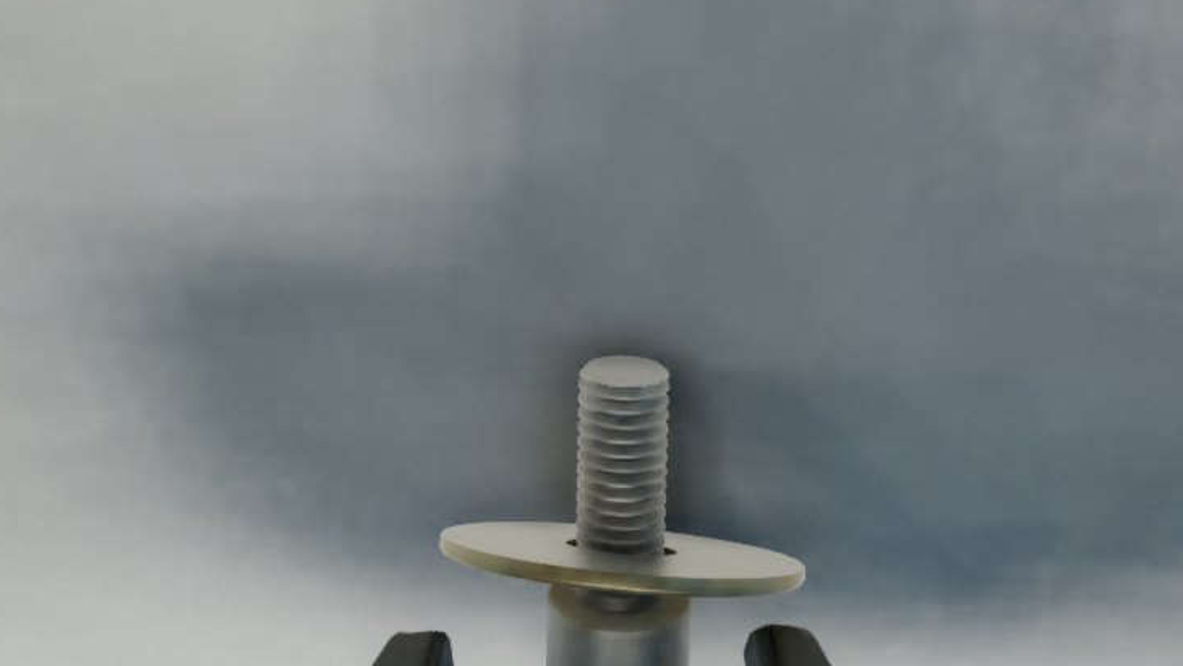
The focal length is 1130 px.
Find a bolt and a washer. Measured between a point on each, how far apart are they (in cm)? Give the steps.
Bolt: at (613, 464), depth ≈ 9.6 cm
Washer: at (469, 543), depth ≈ 9.4 cm
Offset across the image ≈ 1.4 cm
Depth offset = 9.6 - 9.4 = 0.2 cm
Straight-line distance = √(offset across the image² + depth offset²) = √(1.4² + 0.2²) = 1.4 cm
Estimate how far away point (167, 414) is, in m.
0.113
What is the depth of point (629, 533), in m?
0.097
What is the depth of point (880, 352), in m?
0.100
